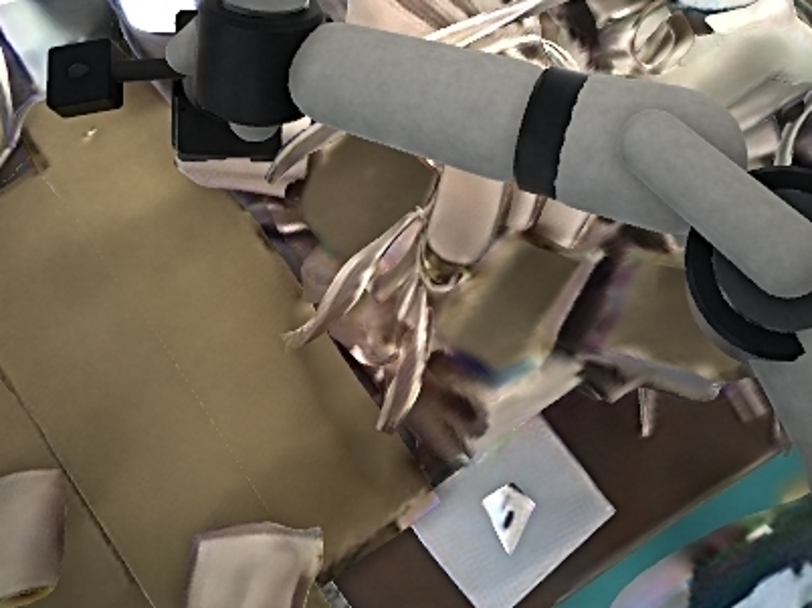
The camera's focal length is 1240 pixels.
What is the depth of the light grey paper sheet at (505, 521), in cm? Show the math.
Actual size ≈ 12.7 cm
Edges: (445, 571), (578, 462)
Size in the image = sqrt((578 - 445)^2 + (571 - 462)^2) = 172 px
Distance from the camera = focal length * actual size / size in the image = 1240 * 12.7 / 172 = 91.6 cm
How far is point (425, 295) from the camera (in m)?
0.785
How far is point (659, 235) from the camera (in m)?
0.819
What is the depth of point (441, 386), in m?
0.833
